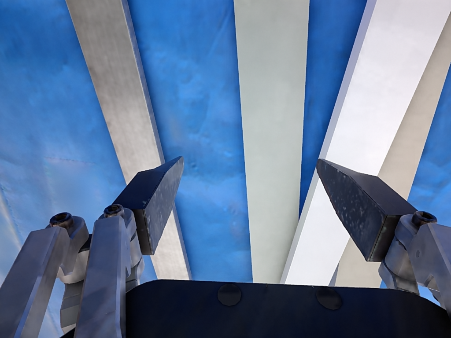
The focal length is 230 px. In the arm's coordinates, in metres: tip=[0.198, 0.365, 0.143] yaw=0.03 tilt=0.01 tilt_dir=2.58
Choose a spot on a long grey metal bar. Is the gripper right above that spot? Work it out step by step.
Long grey metal bar: at (100, 26)
Going straight down, the gripper lands at: (245, 131)
Offset right in the image ≈ -0.102 m
Offset up in the image ≈ 0.071 m
Image right, in the arm's axes = (cos(yaw), sin(yaw)) = (cos(0.03), sin(0.03)) = (1.000, 0.030)
Image up, in the arm's axes = (-sin(yaw), cos(yaw)) = (-0.030, 1.000)
Move = offset right × image right + offset up × image up = -0.102 × (1.000, 0.030) + 0.071 × (-0.030, 1.000) = (-0.104, 0.068) m
Target = tip + move = (0.198, 0.365) + (-0.104, 0.068) = (0.094, 0.433) m
Length of the move = √((-0.104)² + 0.068²) = 0.124 m
Lined up (within 0.02 m)? 0.124 ≥ 0.02, so no
